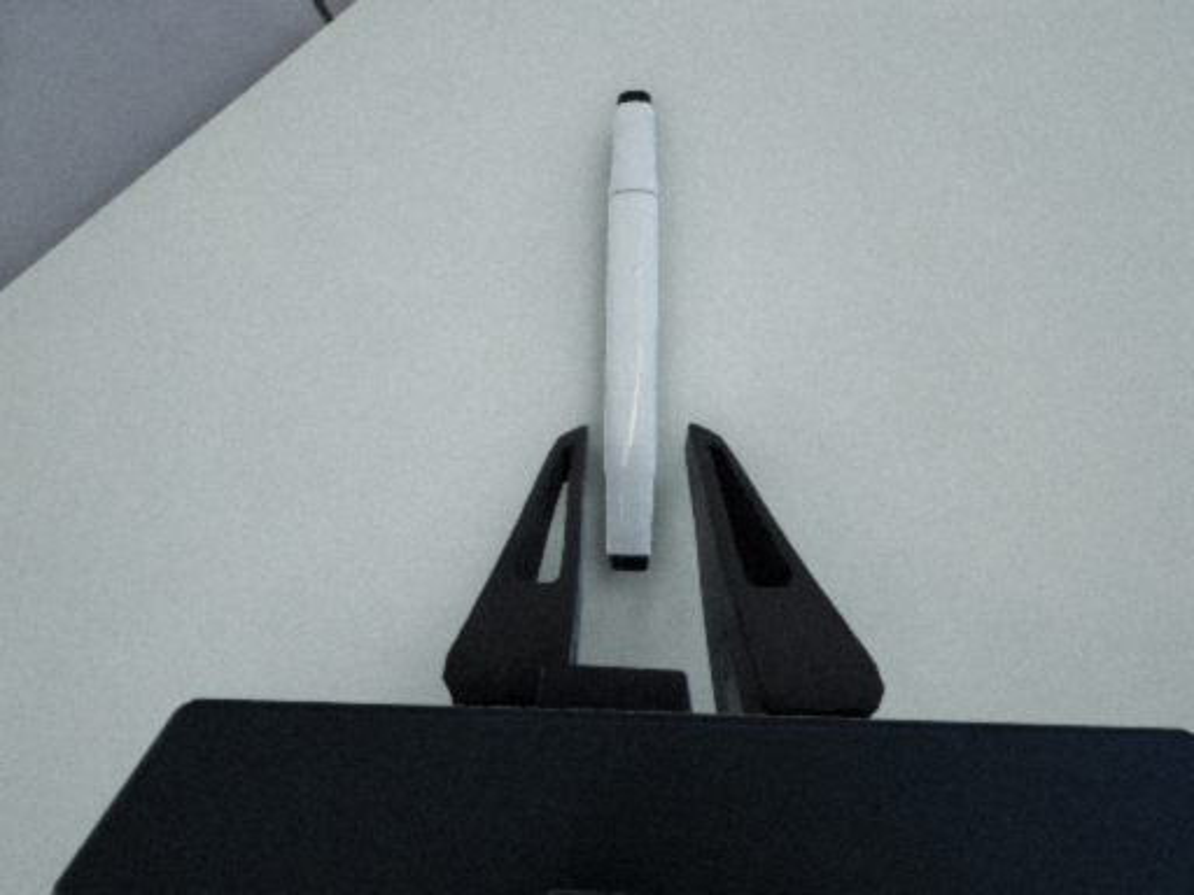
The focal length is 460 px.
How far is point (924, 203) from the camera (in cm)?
15.3
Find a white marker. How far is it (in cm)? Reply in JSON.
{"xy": [640, 318], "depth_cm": 13.7}
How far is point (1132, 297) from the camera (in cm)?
14.7
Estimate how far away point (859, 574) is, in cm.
14.2
